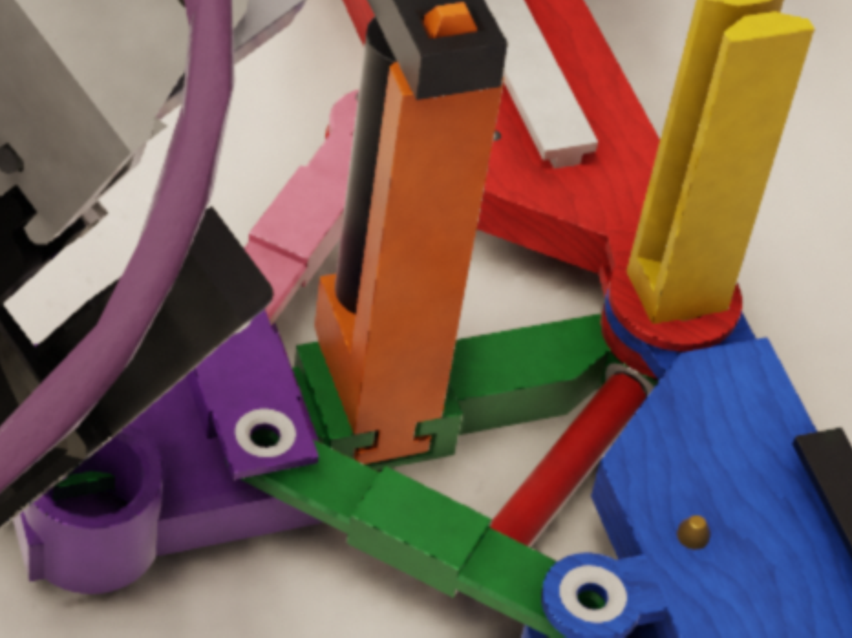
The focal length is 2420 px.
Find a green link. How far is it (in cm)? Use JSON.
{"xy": [503, 584], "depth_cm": 58.1}
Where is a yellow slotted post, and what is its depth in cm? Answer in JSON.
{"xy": [690, 271], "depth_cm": 62.1}
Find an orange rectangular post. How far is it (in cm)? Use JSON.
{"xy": [428, 223], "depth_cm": 56.4}
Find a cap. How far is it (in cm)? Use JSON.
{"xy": [459, 63], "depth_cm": 52.3}
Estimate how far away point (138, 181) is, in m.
0.70
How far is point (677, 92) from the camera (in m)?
0.59
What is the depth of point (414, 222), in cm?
56.2
